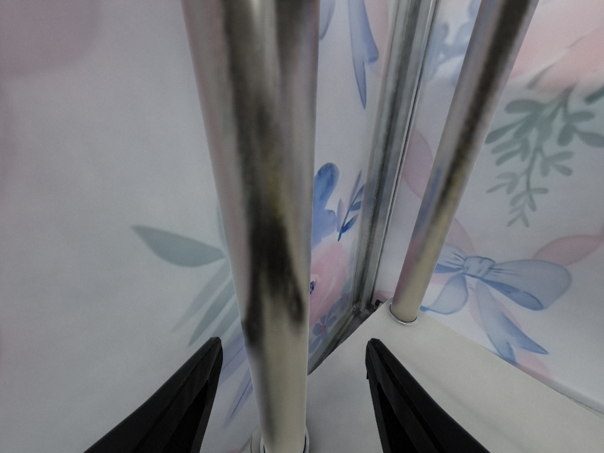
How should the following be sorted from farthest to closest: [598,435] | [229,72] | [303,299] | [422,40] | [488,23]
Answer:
[422,40]
[598,435]
[488,23]
[303,299]
[229,72]

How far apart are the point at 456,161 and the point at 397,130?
108mm

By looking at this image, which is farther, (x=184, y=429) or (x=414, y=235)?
(x=414, y=235)

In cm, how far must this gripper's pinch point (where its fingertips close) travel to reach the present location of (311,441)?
9.4

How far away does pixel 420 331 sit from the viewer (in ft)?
0.674

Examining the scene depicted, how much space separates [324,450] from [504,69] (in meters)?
0.251

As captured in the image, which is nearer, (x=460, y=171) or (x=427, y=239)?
(x=460, y=171)

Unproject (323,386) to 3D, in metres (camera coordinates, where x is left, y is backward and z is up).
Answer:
(-0.017, -0.162, -0.125)

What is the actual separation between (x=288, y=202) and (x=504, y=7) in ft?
0.540

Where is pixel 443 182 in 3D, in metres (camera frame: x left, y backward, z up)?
(-0.103, -0.150, 0.032)

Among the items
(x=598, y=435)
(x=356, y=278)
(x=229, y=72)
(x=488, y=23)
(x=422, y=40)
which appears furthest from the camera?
(x=356, y=278)

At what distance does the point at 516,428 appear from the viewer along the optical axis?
0.463 feet

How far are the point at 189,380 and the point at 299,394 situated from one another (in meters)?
0.048

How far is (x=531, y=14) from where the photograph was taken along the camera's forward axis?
4.22 inches

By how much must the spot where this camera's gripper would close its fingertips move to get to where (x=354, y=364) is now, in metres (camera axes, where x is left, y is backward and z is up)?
(-0.048, -0.085, -0.063)

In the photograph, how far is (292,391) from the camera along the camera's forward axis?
0.083 m

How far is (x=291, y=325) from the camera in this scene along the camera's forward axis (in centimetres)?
6.5

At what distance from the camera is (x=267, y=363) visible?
7.2 centimetres

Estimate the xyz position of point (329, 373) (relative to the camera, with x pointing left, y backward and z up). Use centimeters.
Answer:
(-2.3, -17.0, -12.1)

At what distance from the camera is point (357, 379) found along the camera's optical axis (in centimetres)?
16.6

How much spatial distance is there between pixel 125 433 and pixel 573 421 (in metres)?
0.267

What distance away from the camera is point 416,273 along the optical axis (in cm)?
18.6

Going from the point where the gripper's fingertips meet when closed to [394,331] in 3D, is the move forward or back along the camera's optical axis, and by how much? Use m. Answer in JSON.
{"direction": "forward", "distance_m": 0.113}

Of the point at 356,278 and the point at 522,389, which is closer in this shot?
the point at 522,389

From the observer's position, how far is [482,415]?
147 millimetres

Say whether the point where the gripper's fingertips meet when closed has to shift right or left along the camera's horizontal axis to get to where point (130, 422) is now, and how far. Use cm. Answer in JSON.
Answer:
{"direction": "left", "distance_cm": 4.0}

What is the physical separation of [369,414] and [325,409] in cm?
3.1
